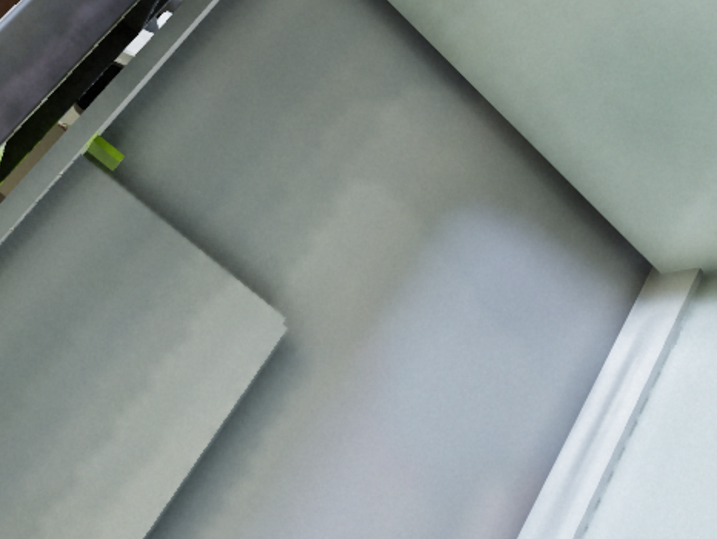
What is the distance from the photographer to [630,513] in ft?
0.67

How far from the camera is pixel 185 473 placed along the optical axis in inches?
7.15

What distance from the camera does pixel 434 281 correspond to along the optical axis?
0.737 ft

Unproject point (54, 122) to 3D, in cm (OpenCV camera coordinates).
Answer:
(-6.8, -3.3, 19.0)

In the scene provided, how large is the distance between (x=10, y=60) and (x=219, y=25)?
0.239ft

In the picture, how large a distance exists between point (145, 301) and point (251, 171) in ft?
0.14

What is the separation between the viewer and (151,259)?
0.18m

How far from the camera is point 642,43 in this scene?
0.19 metres

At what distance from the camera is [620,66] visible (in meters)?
0.20

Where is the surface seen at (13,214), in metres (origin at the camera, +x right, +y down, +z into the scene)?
(-0.066, -0.011, 0.163)

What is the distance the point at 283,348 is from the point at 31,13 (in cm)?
9.4

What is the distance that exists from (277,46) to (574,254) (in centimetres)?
10.2

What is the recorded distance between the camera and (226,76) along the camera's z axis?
20.6cm

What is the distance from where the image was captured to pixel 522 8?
20.0 centimetres

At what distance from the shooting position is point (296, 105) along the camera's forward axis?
21.4cm

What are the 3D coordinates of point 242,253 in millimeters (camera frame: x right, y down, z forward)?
(-28, -4, 202)

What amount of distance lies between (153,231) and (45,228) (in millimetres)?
22

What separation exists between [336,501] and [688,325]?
4.15 inches
